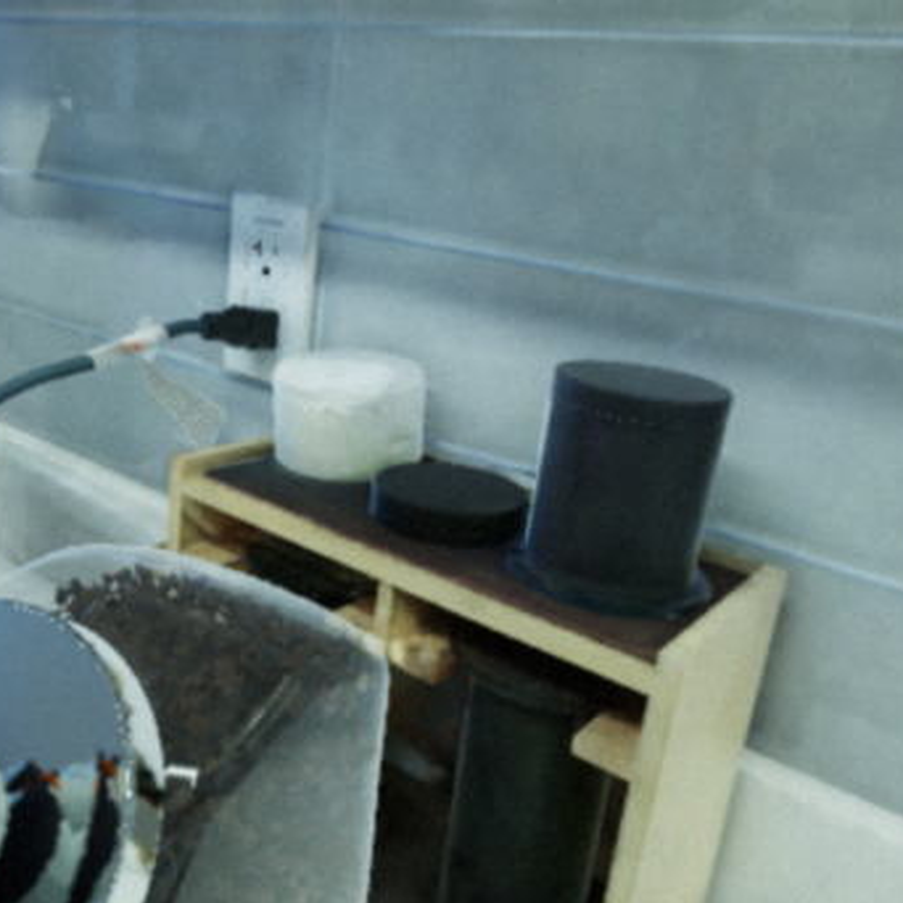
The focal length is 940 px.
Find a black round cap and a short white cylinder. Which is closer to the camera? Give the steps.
Black round cap: pixel (487, 518), depth ≈ 39.3 cm
Short white cylinder: pixel (344, 439), depth ≈ 44.8 cm
Compare the depths: 39.3 < 44.8
Answer: black round cap
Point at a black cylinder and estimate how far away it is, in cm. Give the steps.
Pixel: (645, 466)
Endpoints: (602, 615), (632, 364)
Span in pixels = sqrt((632 - 602)^2 + (615 - 364)^2) = 253 px
Actual span ≈ 10.0 cm
Distance = focal length * actual span / span in pixels = 940 * 10.0 / 253 = 37.2 cm
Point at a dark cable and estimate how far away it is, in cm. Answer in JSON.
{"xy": [257, 323], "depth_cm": 54.9}
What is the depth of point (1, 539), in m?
0.78
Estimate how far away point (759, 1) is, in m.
0.38
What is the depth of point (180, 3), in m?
0.57
